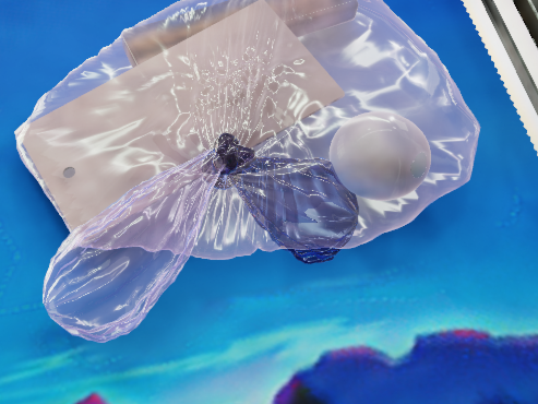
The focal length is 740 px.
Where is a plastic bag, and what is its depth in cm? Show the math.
Location: (238, 166)
Edge pixels: (53, 204), (441, 63)
Apparent span = √((441 - 53)² + (204 - 63)²) = 413 px
Actual span ≈ 25.9 cm
Distance from the camera = focal length · actual span / apparent span = 740 · 25.9 / 413 = 46.4 cm
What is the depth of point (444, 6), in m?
0.56
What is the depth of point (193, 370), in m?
0.43
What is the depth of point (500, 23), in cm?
56.5
